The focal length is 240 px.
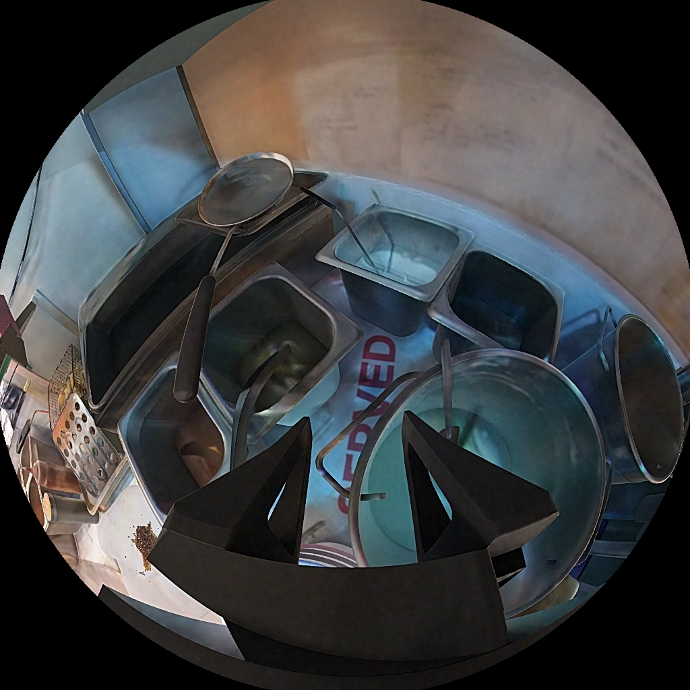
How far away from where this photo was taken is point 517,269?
269 mm

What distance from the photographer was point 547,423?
0.584ft

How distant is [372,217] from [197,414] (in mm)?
417

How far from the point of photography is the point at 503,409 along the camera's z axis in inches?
9.35

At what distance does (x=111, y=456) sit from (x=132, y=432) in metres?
0.30

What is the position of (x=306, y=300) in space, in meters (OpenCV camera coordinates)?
(-0.044, -0.052, 0.279)

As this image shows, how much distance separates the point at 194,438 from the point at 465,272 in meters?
0.48

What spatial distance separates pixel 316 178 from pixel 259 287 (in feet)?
0.80

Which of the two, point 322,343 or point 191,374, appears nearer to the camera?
point 191,374

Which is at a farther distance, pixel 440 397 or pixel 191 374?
pixel 440 397

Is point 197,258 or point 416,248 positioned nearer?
point 416,248

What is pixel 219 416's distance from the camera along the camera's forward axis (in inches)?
8.33

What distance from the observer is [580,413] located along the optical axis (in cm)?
13.3

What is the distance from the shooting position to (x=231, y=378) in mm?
317

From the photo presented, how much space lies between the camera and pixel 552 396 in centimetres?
16.1

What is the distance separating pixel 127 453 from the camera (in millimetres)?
198

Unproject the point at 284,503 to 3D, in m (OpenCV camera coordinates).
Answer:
(-0.025, 0.065, 0.083)

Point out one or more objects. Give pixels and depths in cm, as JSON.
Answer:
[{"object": "perforated metal rack", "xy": [116, 445], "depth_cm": 30.8}, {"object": "ladle", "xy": [448, 420], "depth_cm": 18.4}, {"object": "strainer", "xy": [242, 196], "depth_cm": 36.1}, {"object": "steel pan", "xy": [399, 255], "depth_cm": 38.4}]
